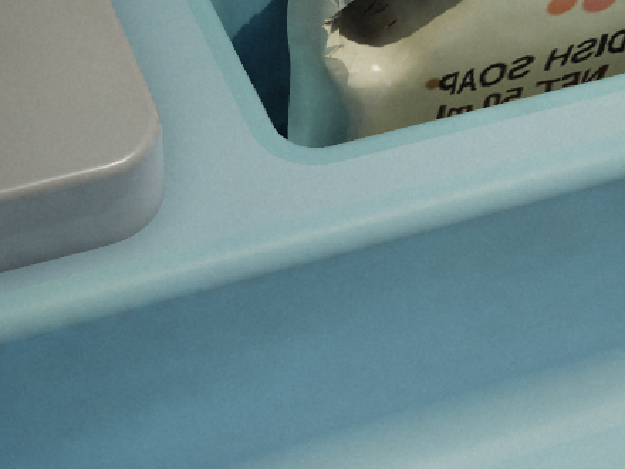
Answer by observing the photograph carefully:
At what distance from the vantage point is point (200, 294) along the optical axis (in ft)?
0.650

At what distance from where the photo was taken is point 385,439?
246 mm

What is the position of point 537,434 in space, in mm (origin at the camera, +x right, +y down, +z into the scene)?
(38, 34, 254)

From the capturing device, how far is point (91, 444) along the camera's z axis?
0.706 ft

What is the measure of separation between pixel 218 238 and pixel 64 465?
0.146ft

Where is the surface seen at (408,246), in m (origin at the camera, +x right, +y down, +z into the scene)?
(0.013, 0.002, 0.209)

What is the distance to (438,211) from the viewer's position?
0.207m

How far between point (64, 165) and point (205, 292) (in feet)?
0.088

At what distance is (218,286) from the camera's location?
0.198 metres

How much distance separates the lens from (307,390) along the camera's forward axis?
227 mm

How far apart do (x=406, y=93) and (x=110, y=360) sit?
6.3 centimetres

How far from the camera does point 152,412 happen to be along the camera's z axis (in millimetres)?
215

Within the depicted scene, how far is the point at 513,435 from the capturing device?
0.253 meters

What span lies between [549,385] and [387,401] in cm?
3.2

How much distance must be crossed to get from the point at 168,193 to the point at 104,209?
0.014 meters

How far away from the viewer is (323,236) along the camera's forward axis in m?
0.202

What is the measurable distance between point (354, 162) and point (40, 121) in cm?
4.6

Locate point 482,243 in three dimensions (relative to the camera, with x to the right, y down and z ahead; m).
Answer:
(0.024, 0.001, 0.216)
